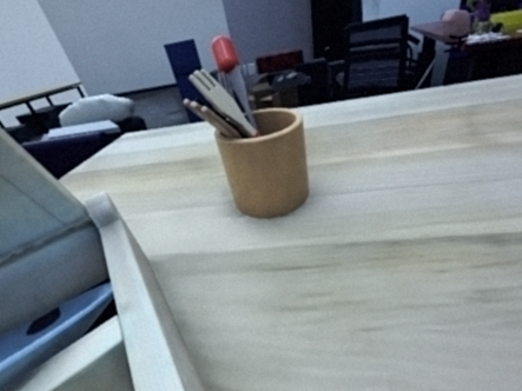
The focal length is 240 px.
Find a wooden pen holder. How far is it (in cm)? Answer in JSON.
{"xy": [252, 176], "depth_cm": 14.4}
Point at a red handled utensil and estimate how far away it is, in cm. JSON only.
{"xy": [228, 59], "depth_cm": 17.6}
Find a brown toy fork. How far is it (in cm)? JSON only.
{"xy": [206, 112], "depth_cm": 11.8}
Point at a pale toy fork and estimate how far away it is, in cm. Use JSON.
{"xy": [223, 98], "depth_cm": 15.3}
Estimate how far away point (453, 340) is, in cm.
8.8
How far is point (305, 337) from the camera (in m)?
0.098
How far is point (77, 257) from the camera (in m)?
0.114
